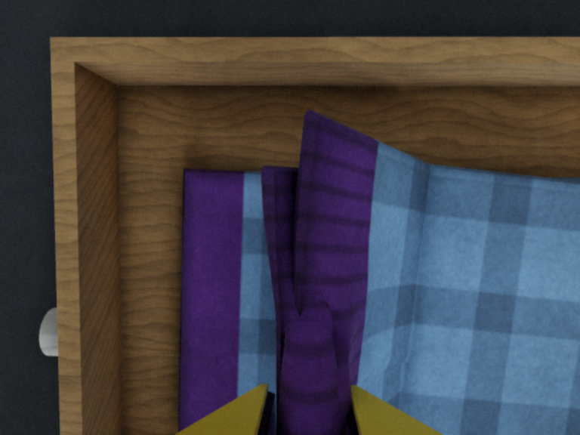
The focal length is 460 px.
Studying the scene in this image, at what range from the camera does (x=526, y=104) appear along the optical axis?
18.1cm

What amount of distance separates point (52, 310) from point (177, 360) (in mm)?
53

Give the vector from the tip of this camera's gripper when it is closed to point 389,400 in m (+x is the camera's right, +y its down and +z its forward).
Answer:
(0.029, 0.013, 0.051)

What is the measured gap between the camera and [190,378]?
0.185m

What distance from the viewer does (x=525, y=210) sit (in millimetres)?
166

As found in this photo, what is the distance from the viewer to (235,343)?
183 mm

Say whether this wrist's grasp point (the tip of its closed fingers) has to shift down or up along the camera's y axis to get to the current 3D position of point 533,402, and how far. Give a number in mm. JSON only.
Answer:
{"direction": "down", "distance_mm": 20}

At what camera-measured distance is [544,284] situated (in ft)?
0.550

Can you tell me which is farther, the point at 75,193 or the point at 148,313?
the point at 148,313

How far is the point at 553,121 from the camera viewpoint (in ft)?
0.594

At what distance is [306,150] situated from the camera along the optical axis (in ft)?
0.357

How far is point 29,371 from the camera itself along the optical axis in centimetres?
20.0

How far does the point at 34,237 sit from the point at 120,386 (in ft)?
0.238

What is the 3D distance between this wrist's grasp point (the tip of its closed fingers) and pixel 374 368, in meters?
0.042

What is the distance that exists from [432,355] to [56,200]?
0.466 ft

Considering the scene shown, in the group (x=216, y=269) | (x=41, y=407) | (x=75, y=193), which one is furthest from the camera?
(x=41, y=407)

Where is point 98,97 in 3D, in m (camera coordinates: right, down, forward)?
(-0.070, -0.044, 0.169)

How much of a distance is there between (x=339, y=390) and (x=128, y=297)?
124 mm

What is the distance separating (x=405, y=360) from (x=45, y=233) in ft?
0.508

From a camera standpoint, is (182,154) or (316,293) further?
(182,154)

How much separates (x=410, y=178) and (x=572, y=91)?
0.084m

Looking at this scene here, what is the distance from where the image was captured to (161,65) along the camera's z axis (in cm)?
15.4

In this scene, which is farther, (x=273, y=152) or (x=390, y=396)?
(x=273, y=152)

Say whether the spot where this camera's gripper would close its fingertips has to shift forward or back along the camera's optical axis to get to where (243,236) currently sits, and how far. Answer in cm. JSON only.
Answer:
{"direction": "forward", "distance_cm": 7.4}

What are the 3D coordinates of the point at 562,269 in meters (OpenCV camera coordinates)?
(0.099, 0.019, 0.168)

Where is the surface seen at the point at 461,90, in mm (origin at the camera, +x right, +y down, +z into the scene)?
(67, -50, 181)

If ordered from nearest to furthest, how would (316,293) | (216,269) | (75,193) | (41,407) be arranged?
(316,293) → (75,193) → (216,269) → (41,407)
